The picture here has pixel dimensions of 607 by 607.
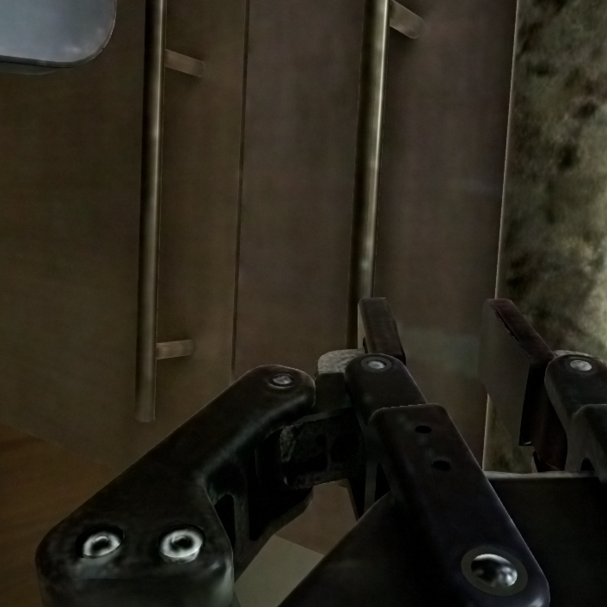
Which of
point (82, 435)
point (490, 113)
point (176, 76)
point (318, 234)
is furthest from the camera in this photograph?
point (82, 435)

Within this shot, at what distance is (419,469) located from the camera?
0.088 meters

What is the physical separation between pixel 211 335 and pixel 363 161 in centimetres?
13.6

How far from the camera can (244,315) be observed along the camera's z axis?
0.311 m

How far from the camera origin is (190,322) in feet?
1.100

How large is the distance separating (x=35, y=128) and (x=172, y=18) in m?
0.139

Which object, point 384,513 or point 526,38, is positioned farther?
point 526,38

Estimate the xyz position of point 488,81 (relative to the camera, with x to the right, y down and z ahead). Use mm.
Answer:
(67, -80, 232)

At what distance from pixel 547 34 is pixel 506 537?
0.161 meters

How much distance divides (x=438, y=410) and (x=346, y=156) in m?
0.187

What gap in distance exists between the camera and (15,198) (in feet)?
1.437

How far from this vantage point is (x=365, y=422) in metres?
0.109

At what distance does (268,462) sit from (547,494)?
5.0 centimetres

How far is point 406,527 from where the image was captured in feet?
0.275

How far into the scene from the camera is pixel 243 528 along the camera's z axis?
108 mm

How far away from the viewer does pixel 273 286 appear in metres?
0.299

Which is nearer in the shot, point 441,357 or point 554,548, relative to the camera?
point 554,548

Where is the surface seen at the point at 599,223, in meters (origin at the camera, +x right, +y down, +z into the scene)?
(0.083, -0.022, 0.181)

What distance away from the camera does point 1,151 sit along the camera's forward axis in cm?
44.8

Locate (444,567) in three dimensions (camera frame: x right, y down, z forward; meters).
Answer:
(0.016, 0.029, 0.072)

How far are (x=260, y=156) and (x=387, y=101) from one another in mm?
70

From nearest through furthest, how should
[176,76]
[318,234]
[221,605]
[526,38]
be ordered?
[221,605] → [526,38] → [318,234] → [176,76]

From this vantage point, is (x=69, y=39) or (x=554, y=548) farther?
(x=69, y=39)
